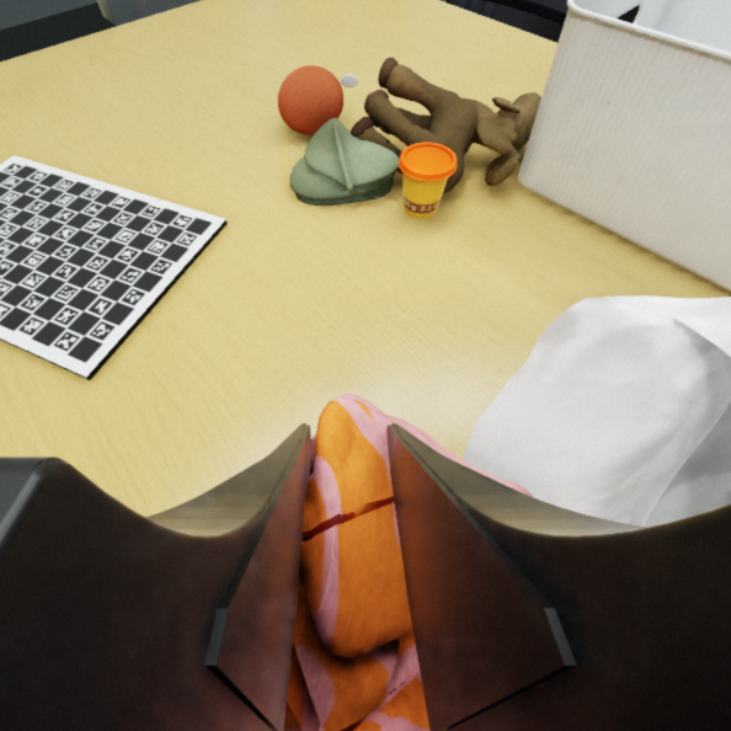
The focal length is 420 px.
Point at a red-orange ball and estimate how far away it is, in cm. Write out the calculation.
Pixel: (314, 91)
Edge pixels: (284, 81), (340, 112)
Apparent size = sqrt((340 - 284)**2 + (112 - 81)**2) = 64 px
Physical size ~ 7.4 cm
Distance = focal length * physical size / apparent size = 420 * 7.4 / 64 = 48.6 cm
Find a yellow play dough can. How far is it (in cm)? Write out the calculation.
Pixel: (428, 199)
Edge pixels: (403, 195), (440, 199)
Apparent size = sqrt((440 - 403)**2 + (199 - 195)**2) = 37 px
Physical size ~ 3.8 cm
Distance = focal length * physical size / apparent size = 420 * 3.8 / 37 = 43.1 cm
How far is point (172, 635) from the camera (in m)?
0.029
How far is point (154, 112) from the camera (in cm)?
58.6
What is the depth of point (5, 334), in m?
0.373
